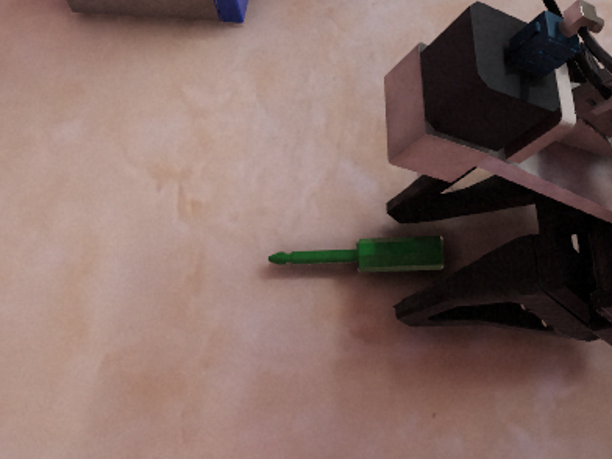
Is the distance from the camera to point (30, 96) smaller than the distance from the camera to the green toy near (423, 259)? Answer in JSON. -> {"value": false}
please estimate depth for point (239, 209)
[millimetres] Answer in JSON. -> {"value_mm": 389}
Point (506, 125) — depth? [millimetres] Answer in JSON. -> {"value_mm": 227}
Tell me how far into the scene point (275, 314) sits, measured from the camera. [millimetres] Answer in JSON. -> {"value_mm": 365}
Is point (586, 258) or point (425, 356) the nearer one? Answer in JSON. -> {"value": "point (586, 258)"}
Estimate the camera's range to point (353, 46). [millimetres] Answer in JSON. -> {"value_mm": 421}
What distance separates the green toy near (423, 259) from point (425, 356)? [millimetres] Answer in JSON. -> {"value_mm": 42}
